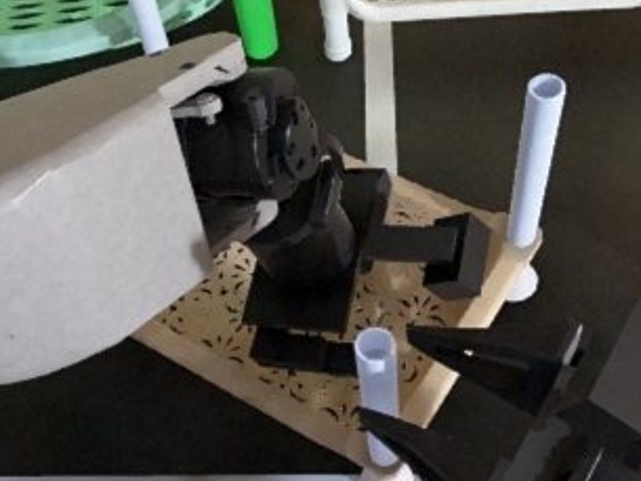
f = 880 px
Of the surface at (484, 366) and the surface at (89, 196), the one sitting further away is the surface at (484, 366).
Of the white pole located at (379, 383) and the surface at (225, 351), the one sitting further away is the surface at (225, 351).
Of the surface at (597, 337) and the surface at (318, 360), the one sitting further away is the surface at (318, 360).
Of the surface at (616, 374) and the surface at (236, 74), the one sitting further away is the surface at (236, 74).
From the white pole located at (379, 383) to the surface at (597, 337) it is 12.5 centimetres.
